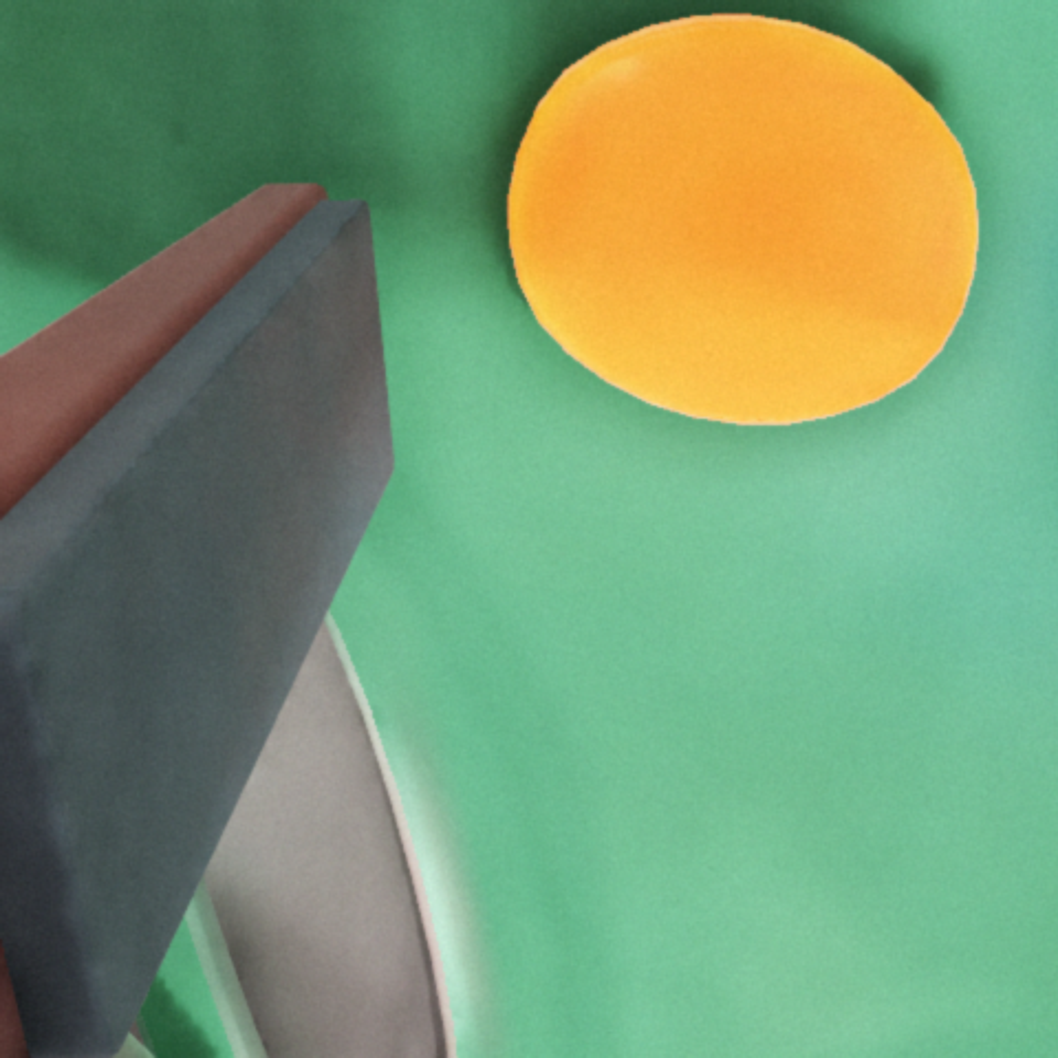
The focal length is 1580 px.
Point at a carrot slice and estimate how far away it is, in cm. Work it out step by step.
Pixel: (664, 201)
Edge pixels: (509, 219), (978, 219)
Size in pixels = 978 - 509 = 469 px
Real size ~ 3.8 cm
Distance = focal length * real size / size in pixels = 1580 * 3.8 / 469 = 12.8 cm
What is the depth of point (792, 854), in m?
0.162
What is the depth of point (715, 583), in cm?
14.9
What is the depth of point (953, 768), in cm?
15.8
